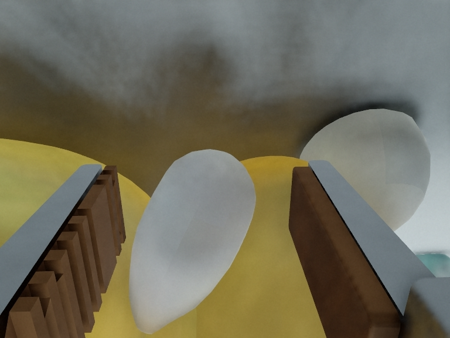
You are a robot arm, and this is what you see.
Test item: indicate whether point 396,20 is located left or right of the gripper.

right

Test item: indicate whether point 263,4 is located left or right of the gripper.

right

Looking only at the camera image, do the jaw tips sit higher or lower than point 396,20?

lower

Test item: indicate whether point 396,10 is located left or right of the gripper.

right

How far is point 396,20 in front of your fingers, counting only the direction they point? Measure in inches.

about 0.7 in

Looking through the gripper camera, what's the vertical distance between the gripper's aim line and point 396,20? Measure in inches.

up by 1.3 in

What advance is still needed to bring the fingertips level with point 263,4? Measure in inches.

about 0.6 in

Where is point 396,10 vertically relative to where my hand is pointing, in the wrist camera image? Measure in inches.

up by 1.3 in

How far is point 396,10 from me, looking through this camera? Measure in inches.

about 3.0 in

